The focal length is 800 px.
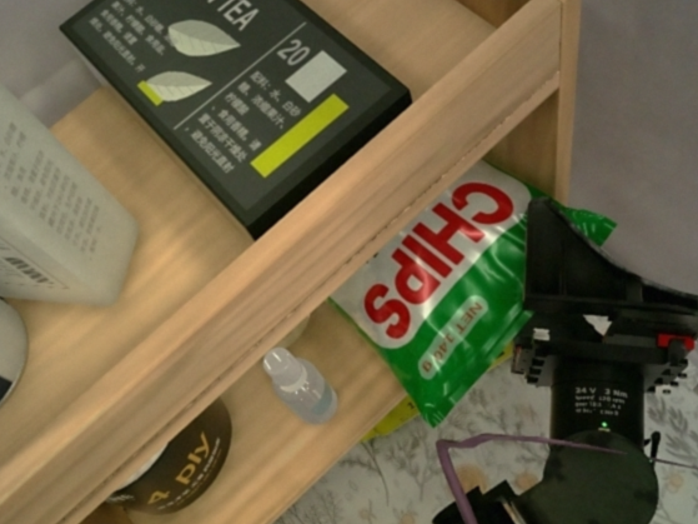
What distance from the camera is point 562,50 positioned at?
40.5 centimetres

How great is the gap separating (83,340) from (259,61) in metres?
0.168

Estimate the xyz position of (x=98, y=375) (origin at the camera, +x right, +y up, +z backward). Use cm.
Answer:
(-12.6, -5.7, -40.0)

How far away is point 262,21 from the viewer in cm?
40.8

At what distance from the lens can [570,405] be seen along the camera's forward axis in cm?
48.1

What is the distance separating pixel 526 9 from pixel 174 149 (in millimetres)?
180

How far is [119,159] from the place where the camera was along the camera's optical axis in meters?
0.456

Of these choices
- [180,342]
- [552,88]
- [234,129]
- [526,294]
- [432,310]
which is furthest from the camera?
[432,310]

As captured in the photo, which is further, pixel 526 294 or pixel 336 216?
pixel 526 294

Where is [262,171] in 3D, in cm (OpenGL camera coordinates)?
(-4.0, 4.1, -36.9)

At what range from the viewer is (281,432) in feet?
1.947

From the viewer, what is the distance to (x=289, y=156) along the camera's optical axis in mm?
369

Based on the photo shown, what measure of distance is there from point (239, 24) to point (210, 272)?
0.128 metres

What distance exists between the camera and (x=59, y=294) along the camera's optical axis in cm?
40.9

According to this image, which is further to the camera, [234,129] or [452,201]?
[452,201]

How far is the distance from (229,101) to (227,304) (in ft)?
0.347

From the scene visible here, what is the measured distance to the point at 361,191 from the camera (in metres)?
0.362
